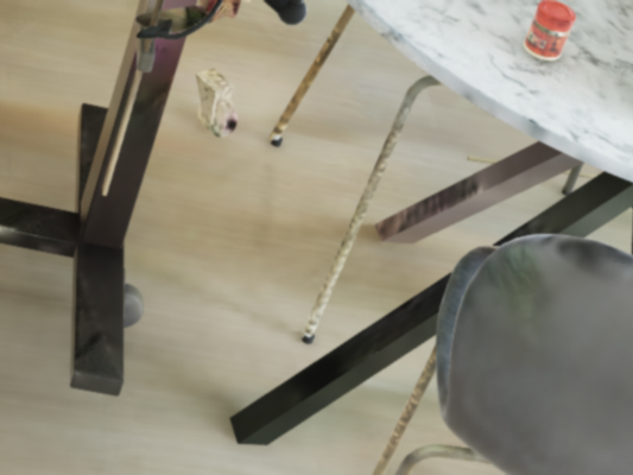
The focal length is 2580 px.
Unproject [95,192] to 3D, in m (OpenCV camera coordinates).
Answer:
(-0.286, -0.058, 3.340)

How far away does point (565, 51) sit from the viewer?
2863mm

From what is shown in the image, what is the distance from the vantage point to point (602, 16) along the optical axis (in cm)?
295.2

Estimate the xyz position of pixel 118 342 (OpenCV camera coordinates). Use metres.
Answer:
(-0.250, 0.132, 3.243)

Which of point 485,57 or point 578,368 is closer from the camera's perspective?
point 578,368

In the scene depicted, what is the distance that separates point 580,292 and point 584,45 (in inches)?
18.90

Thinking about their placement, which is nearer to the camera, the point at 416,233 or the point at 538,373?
the point at 538,373

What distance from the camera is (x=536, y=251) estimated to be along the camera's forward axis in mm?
2495

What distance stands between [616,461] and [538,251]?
0.258 meters

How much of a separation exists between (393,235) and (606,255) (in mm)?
1323

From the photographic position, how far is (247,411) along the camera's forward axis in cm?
338.1

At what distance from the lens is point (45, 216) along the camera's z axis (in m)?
3.412

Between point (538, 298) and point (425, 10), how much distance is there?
462 millimetres

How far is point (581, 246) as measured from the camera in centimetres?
246.9

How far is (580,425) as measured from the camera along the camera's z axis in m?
2.594

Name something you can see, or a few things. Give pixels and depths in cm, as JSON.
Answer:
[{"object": "small red jar", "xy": [538, 37], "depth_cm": 282.0}]

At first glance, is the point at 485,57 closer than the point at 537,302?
No

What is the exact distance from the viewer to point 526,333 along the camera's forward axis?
255.5 cm
